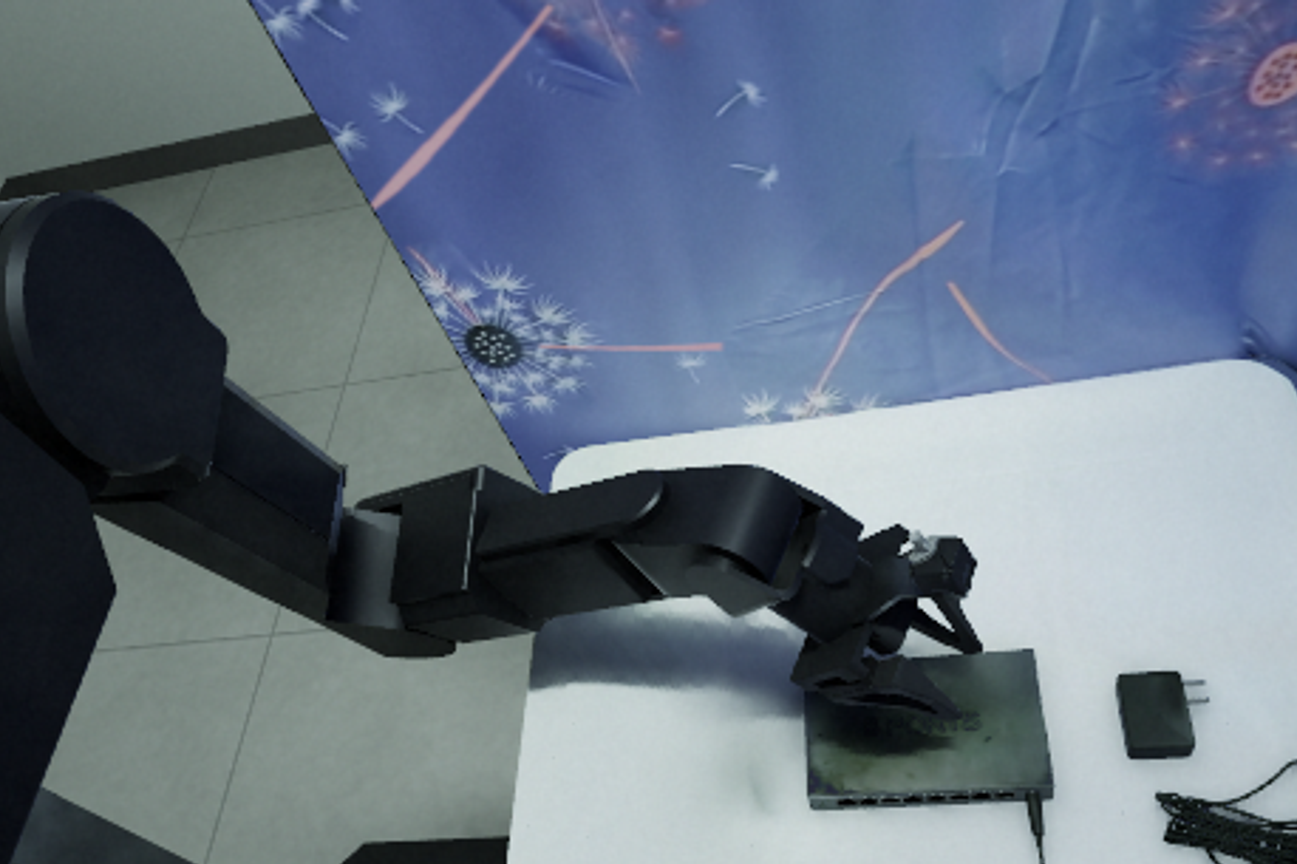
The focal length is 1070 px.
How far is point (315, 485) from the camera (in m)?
0.62
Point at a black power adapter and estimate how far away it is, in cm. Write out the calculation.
Pixel: (1156, 698)
Edges: (1162, 672), (1162, 758)
Apparent size = 758 - 672 = 86 px
Physical size ≈ 5.7 cm
Distance = focal length · physical size / apparent size = 1070 · 5.7 / 86 = 70.9 cm
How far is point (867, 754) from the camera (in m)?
0.71
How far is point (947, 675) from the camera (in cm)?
72.5
